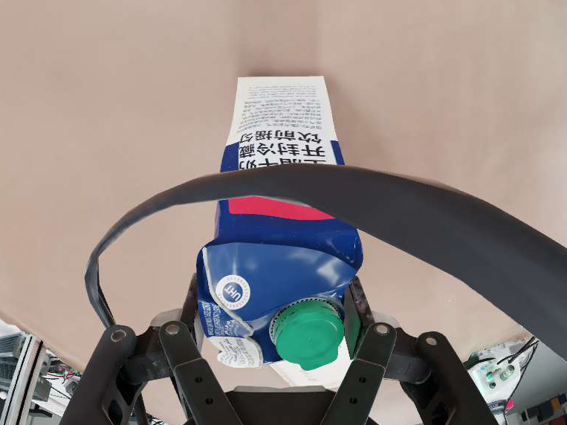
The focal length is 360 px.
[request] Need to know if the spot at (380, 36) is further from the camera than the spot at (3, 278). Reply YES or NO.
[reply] NO
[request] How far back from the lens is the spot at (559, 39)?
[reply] About 270 mm
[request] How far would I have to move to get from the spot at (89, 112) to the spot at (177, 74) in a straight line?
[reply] About 104 mm
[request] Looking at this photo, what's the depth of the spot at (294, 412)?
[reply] About 97 mm
